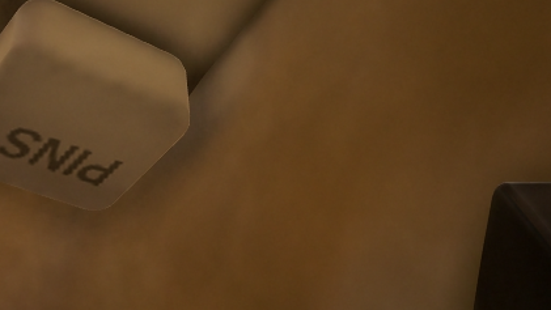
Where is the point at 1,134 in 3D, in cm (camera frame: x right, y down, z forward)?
(-5.7, -0.4, 14.0)

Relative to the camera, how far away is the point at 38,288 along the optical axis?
16.0 centimetres

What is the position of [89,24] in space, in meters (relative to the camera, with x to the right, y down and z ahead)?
(-0.039, -0.028, 0.144)

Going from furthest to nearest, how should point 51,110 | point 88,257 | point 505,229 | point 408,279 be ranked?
point 88,257
point 51,110
point 408,279
point 505,229

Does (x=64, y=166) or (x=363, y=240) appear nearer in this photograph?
(x=363, y=240)

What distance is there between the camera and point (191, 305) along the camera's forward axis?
0.141 metres

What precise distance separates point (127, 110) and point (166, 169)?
2.7 cm

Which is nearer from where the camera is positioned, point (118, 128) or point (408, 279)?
point (408, 279)

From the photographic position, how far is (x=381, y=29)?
12.8 cm

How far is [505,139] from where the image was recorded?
0.351 ft

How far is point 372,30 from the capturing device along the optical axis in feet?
0.425

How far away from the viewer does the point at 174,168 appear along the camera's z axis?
0.531 feet

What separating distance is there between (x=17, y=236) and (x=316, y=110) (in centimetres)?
8.5

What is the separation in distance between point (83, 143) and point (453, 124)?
7.6cm

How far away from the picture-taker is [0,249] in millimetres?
163

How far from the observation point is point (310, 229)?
0.416 ft
